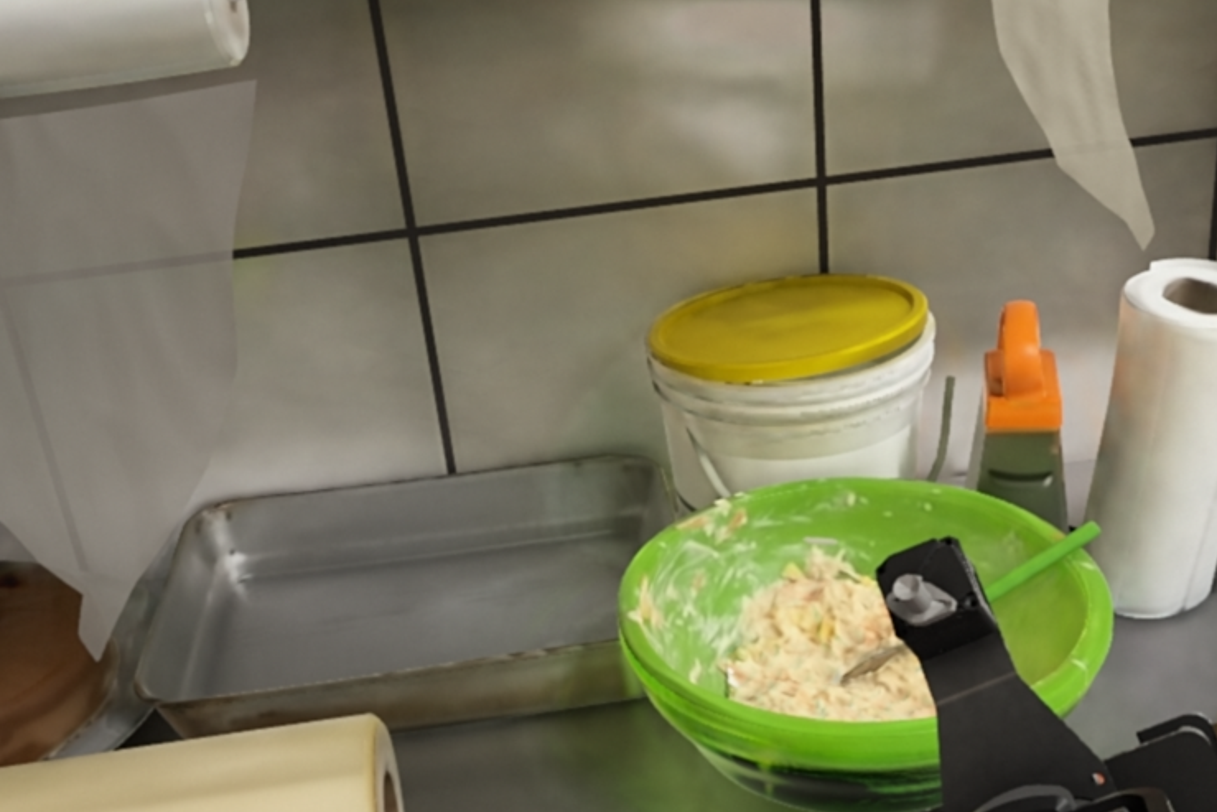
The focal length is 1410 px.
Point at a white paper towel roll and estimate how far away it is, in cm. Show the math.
Position in the image: (1150, 476)
Edge pixels: (1155, 617), (1214, 262)
Size in the image = √((1214 - 1155)² + (617 - 262)²) = 360 px
True size ≈ 23.0 cm
Depth = focal length · true size / size in the image = 1410 · 23.0 / 360 = 90.1 cm
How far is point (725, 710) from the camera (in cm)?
69.6
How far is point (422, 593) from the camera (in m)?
1.043
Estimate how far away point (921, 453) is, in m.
1.118
